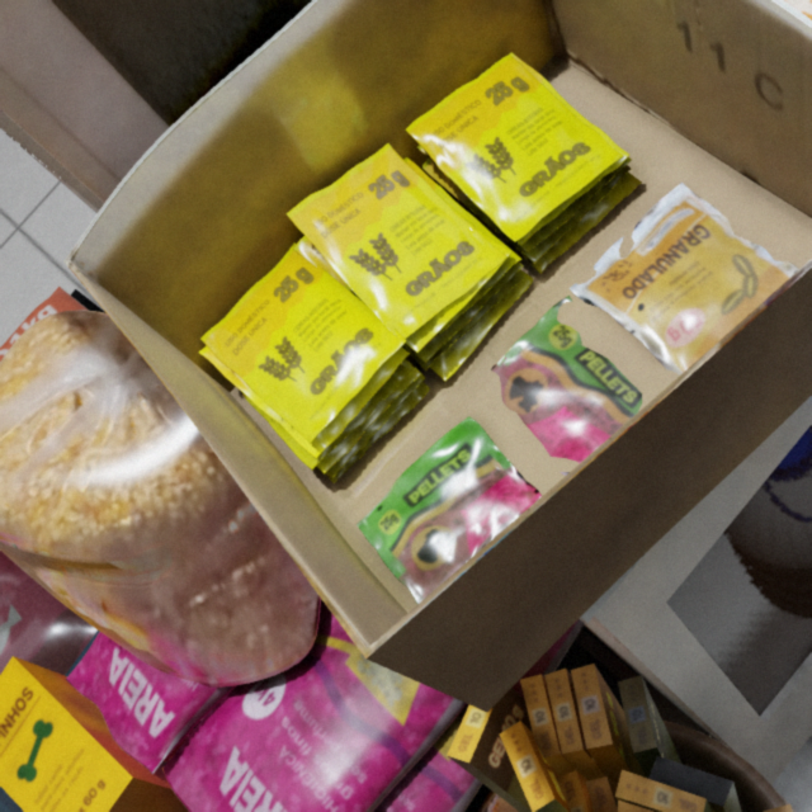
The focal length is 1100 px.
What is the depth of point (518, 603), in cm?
49.6
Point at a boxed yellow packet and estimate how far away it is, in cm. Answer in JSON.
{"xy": [428, 272], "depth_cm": 62.4}
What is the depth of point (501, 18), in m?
0.654
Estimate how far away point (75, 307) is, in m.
1.324
